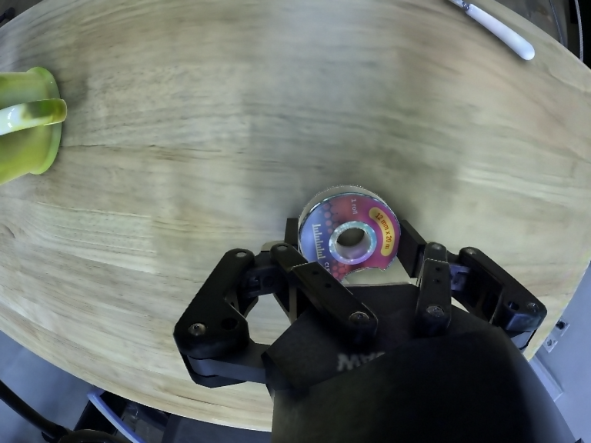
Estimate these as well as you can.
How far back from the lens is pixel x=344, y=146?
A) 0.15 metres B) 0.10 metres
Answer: A)
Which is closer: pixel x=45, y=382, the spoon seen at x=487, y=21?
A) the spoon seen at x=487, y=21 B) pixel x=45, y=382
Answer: A)
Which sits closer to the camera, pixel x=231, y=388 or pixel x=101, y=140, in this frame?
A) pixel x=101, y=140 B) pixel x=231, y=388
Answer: A)
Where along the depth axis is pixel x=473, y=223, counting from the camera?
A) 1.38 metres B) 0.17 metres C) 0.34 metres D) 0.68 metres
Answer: B)
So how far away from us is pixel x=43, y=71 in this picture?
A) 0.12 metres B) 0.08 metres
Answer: A)
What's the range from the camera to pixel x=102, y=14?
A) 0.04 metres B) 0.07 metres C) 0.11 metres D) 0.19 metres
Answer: C)
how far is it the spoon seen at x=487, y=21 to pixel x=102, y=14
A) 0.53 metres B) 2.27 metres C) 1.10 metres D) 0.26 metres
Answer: D)
